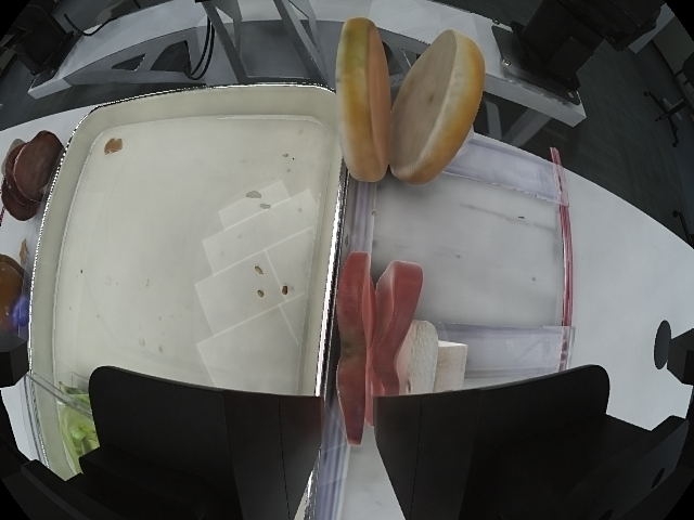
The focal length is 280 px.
1. distance camera the red tomato slice @ (355, 285)
(Unit: inches)
4 inches
2. How far away from the viewer does the bun @ (364, 106) sit? (Unit: inches)
4 inches
3. Point (622, 244) — depth? (Unit: inches)
7 inches
4. From where this photo was taken, how far away is point (364, 445)? (Unit: inches)
6 inches
5. Taking 5 inches as the threshold, is point (395, 187) beyond it from the camera? Yes or no?
yes
6. How far is the bun @ (364, 106) from the red tomato slice @ (355, 285)? (Unit: inches)
3 inches
7. Is point (177, 86) or is point (360, 154) the farther one from the camera?
point (177, 86)
8. which is nearer, point (157, 142) or point (400, 377)
point (400, 377)
